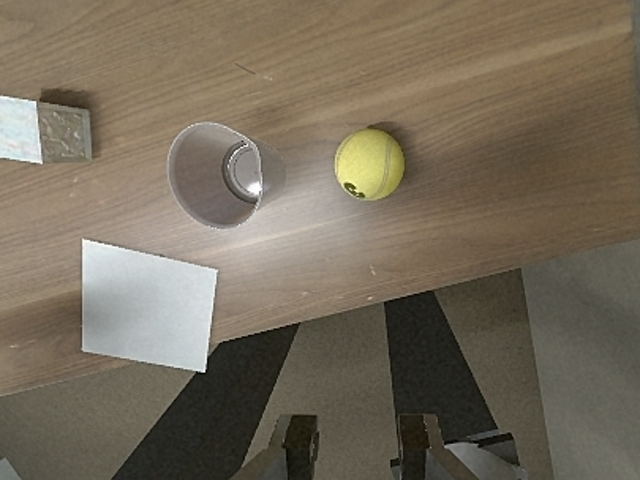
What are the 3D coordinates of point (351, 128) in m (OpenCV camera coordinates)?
(0.039, -0.115, 0.325)

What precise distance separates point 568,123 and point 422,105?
15.2 cm

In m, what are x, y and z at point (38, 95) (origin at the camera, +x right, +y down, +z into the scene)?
(-0.271, -0.145, 0.371)

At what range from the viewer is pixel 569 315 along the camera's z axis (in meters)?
0.885

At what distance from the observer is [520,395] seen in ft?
4.300

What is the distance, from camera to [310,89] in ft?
1.056

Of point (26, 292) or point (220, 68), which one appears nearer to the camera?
point (220, 68)

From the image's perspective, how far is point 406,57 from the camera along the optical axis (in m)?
0.298

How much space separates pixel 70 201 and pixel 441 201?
405 mm

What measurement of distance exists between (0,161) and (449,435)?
62.2 centimetres

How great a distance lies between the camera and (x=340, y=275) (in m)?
0.369

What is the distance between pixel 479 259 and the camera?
0.336 metres

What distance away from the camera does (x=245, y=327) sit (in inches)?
16.01

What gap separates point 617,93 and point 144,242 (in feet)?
1.732

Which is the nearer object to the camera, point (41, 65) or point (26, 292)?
point (41, 65)

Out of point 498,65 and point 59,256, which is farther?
point 59,256

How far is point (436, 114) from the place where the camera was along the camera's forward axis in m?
0.306

